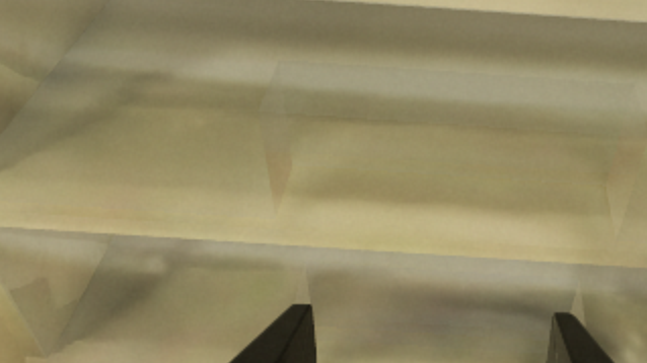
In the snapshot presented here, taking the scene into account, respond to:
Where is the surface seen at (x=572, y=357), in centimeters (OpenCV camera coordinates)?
(3.2, 2.3, 8.7)

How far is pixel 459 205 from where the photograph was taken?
15.6 centimetres

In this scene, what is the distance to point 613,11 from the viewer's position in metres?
0.104

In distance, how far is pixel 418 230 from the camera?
0.498 ft

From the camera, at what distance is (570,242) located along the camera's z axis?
5.73 inches

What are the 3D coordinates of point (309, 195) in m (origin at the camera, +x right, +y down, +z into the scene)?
(-0.002, 0.003, 0.162)

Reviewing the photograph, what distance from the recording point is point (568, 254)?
0.479 ft

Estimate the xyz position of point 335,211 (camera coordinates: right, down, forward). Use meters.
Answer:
(0.003, 0.006, 0.158)

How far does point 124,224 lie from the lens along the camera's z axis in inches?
6.39

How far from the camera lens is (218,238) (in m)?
0.161

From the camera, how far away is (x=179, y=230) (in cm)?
16.1

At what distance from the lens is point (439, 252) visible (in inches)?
6.00
